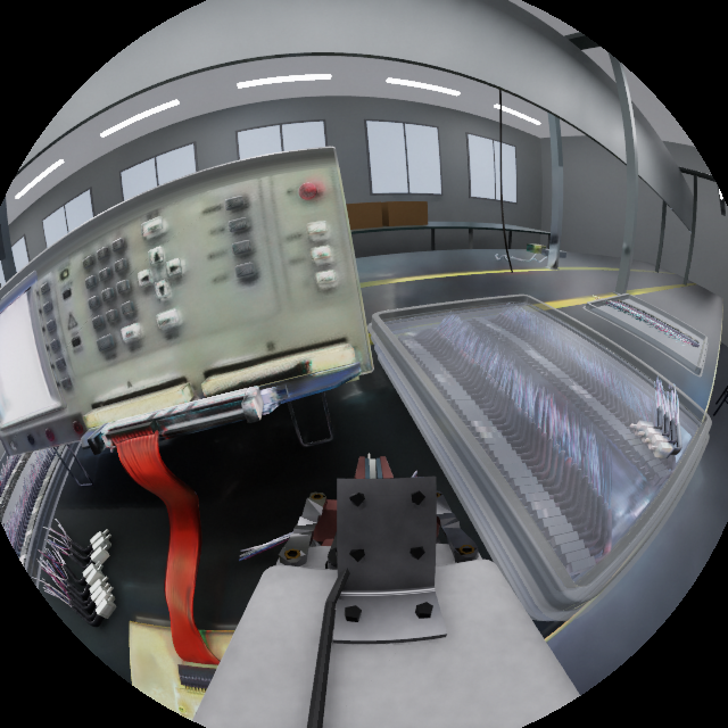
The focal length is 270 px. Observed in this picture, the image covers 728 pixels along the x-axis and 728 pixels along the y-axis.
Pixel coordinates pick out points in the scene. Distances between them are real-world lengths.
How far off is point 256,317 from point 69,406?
0.578ft

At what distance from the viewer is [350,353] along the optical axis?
157 mm

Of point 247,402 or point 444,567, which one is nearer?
point 444,567

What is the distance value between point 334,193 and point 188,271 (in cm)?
9.9

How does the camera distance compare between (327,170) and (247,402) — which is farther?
(327,170)

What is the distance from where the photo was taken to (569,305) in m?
0.54

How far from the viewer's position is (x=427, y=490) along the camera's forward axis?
0.07 metres

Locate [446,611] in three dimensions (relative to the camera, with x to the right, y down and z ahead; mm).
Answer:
(22, 67, 50)

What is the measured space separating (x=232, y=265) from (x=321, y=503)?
138mm

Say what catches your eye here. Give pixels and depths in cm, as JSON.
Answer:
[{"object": "red ribbon cable", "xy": [157, 474], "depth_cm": 9.2}, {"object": "tray", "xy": [530, 374], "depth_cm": 24.0}]

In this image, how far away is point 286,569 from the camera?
68 mm

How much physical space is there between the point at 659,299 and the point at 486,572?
1349 mm

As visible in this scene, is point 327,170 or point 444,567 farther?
point 327,170

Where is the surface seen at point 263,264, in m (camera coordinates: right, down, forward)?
(-0.058, -0.057, 0.143)

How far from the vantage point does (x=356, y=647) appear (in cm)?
3.9

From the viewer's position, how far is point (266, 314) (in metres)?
0.15

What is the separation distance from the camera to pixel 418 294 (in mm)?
620

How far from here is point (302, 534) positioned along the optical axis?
0.313ft
